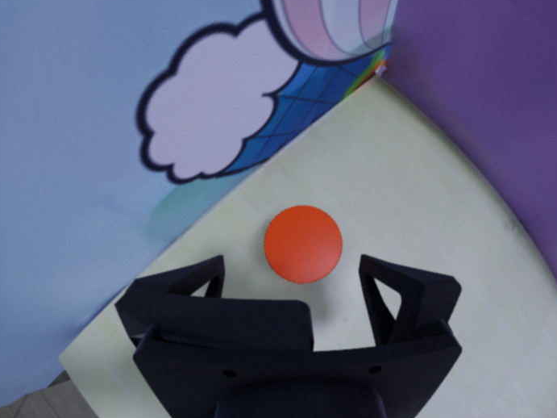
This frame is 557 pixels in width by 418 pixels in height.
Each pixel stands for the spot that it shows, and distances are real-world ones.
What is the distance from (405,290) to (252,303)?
6.6 cm

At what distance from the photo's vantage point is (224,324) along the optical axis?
2.99 inches

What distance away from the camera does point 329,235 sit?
16.7cm

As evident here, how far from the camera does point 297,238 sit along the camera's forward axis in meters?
0.167

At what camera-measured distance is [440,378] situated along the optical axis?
0.213 feet

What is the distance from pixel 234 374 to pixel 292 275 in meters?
0.101

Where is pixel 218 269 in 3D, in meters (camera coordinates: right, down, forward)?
(-0.036, 0.036, 0.150)

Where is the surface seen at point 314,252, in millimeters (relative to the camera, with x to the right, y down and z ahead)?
(23, 28, 165)

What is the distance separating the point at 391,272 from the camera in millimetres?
115

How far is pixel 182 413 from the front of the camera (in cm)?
7.4

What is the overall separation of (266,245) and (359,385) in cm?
11.4

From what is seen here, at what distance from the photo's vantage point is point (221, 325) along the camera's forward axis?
0.076 m

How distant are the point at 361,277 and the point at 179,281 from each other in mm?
112

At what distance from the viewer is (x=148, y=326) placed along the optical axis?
7.4 centimetres

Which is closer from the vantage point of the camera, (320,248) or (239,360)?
(239,360)

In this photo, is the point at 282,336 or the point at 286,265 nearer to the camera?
the point at 282,336

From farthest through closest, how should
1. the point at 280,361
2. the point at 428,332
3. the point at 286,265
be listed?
the point at 286,265 > the point at 428,332 > the point at 280,361
